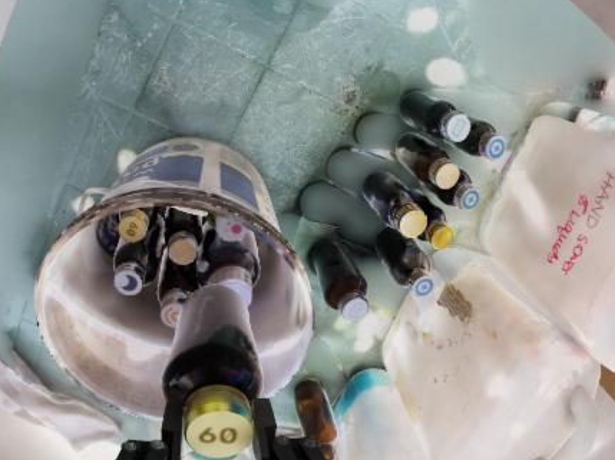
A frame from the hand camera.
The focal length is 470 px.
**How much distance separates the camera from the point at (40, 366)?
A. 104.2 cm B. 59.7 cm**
B

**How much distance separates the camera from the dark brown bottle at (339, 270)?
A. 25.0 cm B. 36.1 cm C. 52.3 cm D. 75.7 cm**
C

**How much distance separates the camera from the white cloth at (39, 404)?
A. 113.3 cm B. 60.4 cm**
B

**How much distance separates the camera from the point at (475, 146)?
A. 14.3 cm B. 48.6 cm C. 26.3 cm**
B

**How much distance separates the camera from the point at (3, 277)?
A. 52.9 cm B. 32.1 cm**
A

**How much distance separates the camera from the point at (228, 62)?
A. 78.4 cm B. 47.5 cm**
B

